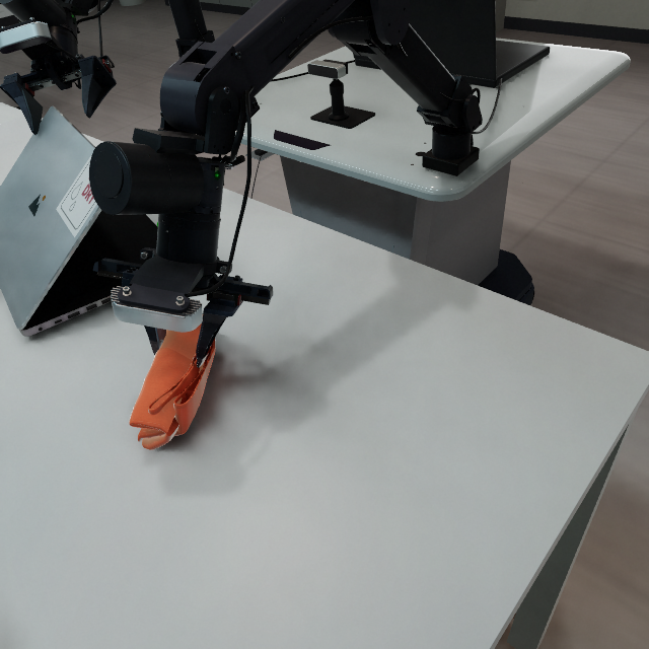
**Question:** Could you work out the distance between the point at (610, 350) and the point at (205, 355)? Answer in m. Leave out the unit.
**Answer:** 0.427

**Question:** Depth reading at the point at (159, 576)? Answer in m. Leave out the unit.
**Answer:** 0.456

**Question:** How far from the camera would you say the point at (197, 388) is? Answer in m. Leave out the unit.
**Answer:** 0.564

**Question:** Check: the point at (60, 399) nearer than 0.3 m to camera?
**Answer:** no

**Question:** how far is the point at (60, 399) from the point at (348, 335) in real life
Answer in m. Leave out the unit.
**Answer:** 0.324

**Question:** Guess how far the point at (492, 71) is from the lens. Answer in m. Leave out the unit.
**Answer:** 1.172

**Question:** Checking: how far is the point at (348, 335) from my camera right now? Answer in m. Leave out the unit.
**Answer:** 0.656

**Question:** camera to the point at (610, 350) distance pls
Answer in m. Leave out the unit.
**Answer:** 0.602

